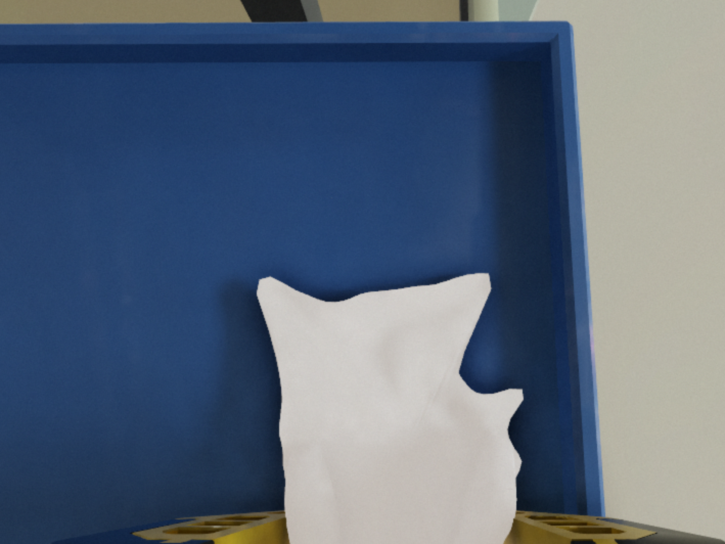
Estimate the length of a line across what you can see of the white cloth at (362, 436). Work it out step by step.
Actual size ~ 6.5 cm
Opposite edges: (280, 438), (508, 435)
Apparent size = sqrt((508 - 280)**2 + (438 - 435)**2) = 228 px
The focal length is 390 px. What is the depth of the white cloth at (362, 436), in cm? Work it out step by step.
Distance from the camera = focal length * actual size / apparent size = 390 * 6.5 / 228 = 11.1 cm
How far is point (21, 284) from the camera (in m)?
0.131
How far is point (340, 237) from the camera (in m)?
0.133
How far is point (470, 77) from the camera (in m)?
0.141
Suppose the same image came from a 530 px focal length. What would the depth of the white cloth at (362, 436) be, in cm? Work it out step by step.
Distance from the camera = focal length * actual size / apparent size = 530 * 6.5 / 228 = 15.1 cm
